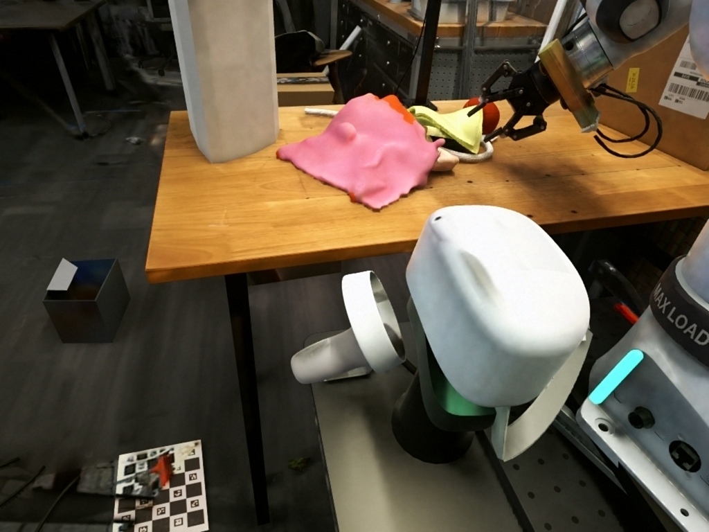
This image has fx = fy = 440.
> How far is it from the white packing material near (222, 125) over to the headset near (495, 294)?
Options: 89.4 cm | 62.2 cm | 128.6 cm | 184.9 cm
62.2 cm
> How far is it from the controller near (329, 355) over to the surface at (83, 327)?
Options: 75.0 cm | 145.8 cm
145.8 cm
> How far is it from the surface at (160, 421) over to the surface at (241, 358)?
Options: 80.9 cm | 310.3 cm | 41.3 cm | 158.4 cm
80.9 cm
> How far is it from the surface at (230, 300) over to the surface at (383, 485)?
Options: 24.6 cm | 36.3 cm
36.3 cm
> How far is it from the surface at (146, 251) over to the surface at (379, 458)?
Options: 192.0 cm | 92.5 cm
192.0 cm
> Estimate depth: the surface at (230, 300).
Options: 36.0 cm | 65.7 cm
65.7 cm
> From where this photo was taken, how far away is the controller near (329, 355)?
Options: 102.8 cm | 41.4 cm | 26.3 cm | 65.2 cm
41.4 cm
> How far is the headset near (495, 294) from me, looking through this camera?
Options: 48.2 cm | 81.1 cm | 28.6 cm | 17.0 cm
28.6 cm
